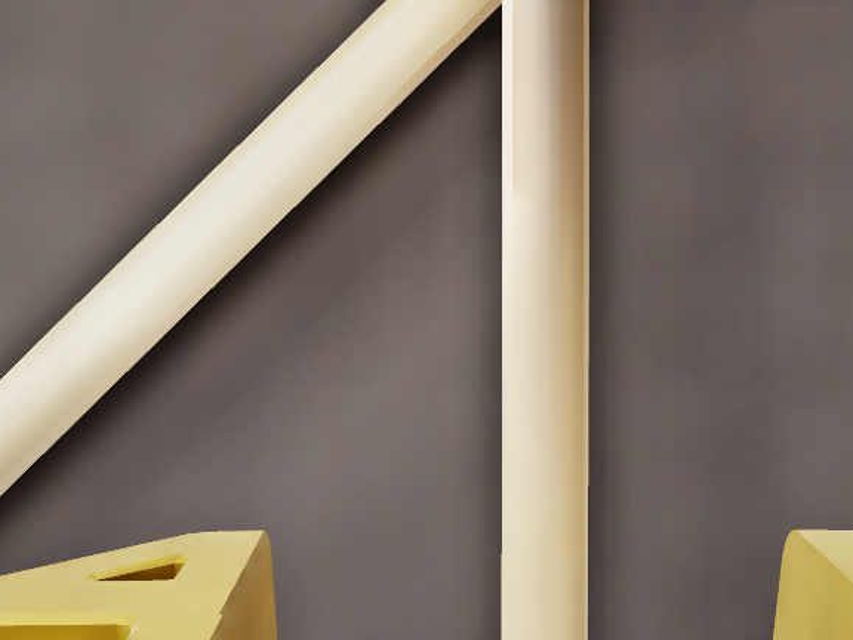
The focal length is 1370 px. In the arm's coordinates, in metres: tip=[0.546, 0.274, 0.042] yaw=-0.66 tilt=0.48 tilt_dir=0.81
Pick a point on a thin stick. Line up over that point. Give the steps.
Thin stick: at (530, 388)
Spot straight below the gripper: (479, 510)
Offset right in the image: about 0.003 m
Offset up in the image: about 0.012 m
Image right, in the arm's axes = (cos(yaw), sin(yaw)) = (cos(-0.66), sin(-0.66)) = (0.790, -0.613)
Image up, in the arm's axes = (-sin(yaw), cos(yaw)) = (0.613, 0.790)
Move = offset right * image right + offset up * image up = 0.003 * (0.790, -0.613) + 0.012 * (0.613, 0.790) = (0.010, 0.008) m
Goal = tip + move = (0.546, 0.274) + (0.010, 0.008) = (0.556, 0.282) m
Length of the move = sqrt(0.010^2 + 0.008^2) = 0.013 m
Lined up to begin with (within 0.02 m)? 0.013 < 0.02, so yes
